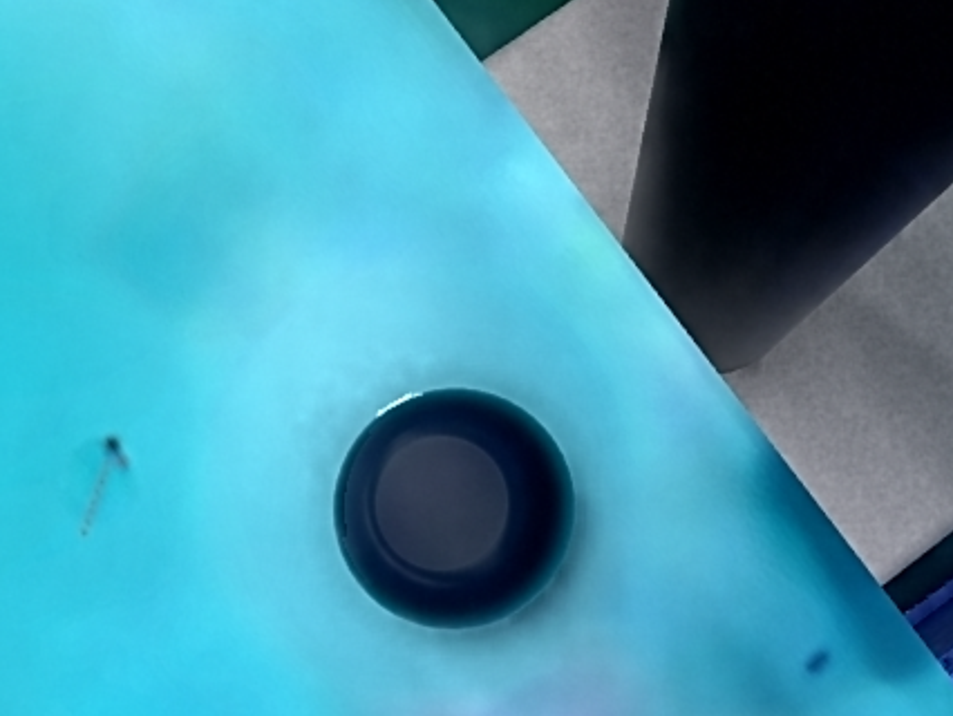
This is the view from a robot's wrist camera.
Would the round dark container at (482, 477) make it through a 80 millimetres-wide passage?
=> yes
